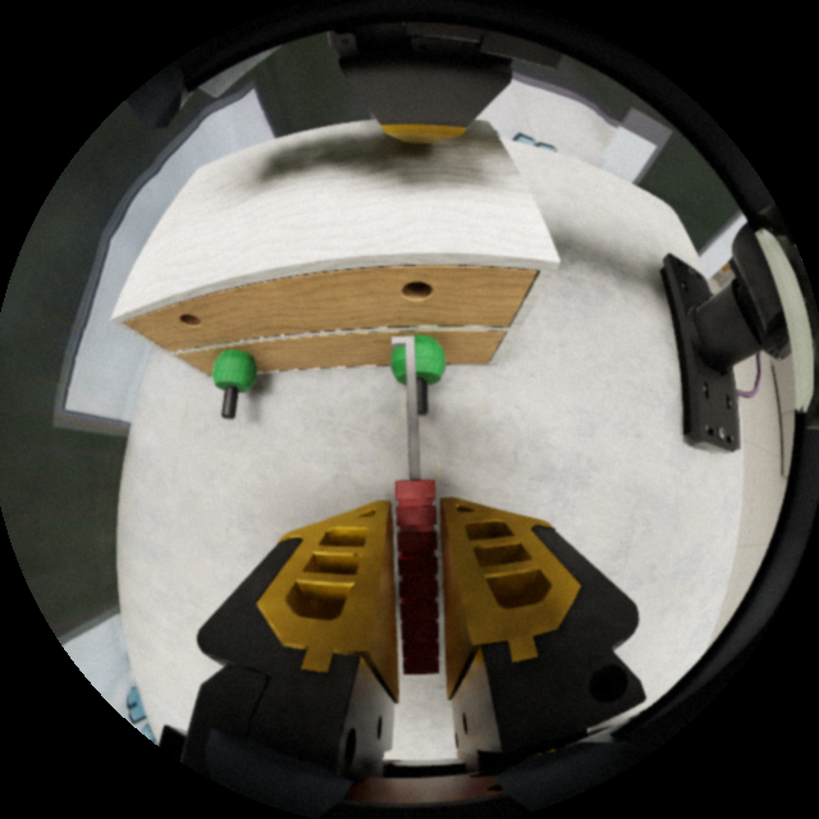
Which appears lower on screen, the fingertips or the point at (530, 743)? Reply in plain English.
In the image, the point at (530, 743) appears lower than the fingertips.
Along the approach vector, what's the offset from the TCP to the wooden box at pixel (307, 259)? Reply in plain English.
Counting only the direction the gripper points, the wooden box at pixel (307, 259) is ahead of the jaw tips by 32 mm.
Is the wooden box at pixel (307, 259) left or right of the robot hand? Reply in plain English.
Relative to my fingers, the wooden box at pixel (307, 259) is on my left.
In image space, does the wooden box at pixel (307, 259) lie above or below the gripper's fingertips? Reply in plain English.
The wooden box at pixel (307, 259) appears above the gripper's fingertips in the photo.
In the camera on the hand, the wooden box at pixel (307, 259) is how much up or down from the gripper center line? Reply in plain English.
In the gripper's frame, the wooden box at pixel (307, 259) sits relative to its pointing line, up or down, at 78 mm up.
